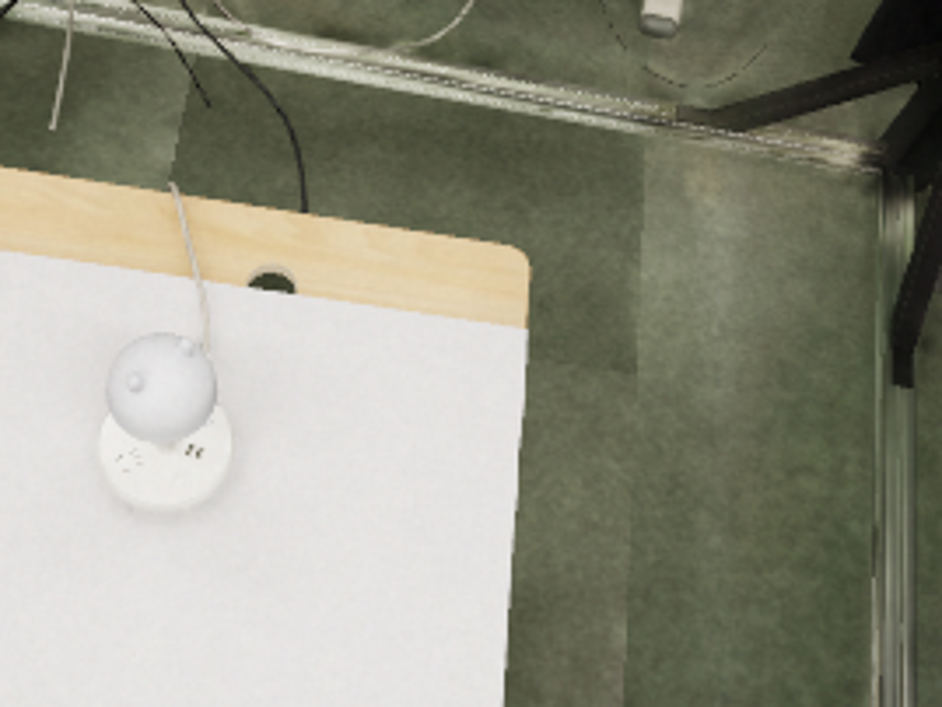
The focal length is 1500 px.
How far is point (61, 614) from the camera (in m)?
1.27
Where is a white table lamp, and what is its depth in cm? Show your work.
Location: (155, 467)
Edge pixels: (101, 423), (231, 423)
Size in pixels = 231 − 101 = 130 px
Real size ≈ 11.2 cm
Distance from the camera = focal length × real size / size in pixels = 1500 × 11.2 / 130 = 129.2 cm
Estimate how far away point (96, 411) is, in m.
1.35
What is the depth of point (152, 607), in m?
1.28
